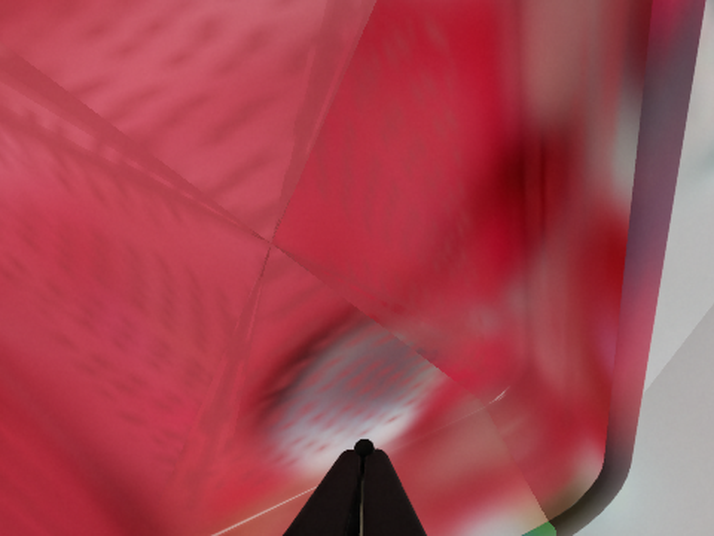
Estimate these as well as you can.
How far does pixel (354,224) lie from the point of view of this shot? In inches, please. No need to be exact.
9

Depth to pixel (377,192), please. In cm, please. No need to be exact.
22

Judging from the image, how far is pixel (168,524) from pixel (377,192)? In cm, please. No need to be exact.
18

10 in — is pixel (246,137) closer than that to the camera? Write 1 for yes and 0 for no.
1

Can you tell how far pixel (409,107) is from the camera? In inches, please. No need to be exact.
8

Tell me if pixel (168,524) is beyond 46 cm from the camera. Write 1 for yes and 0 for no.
0

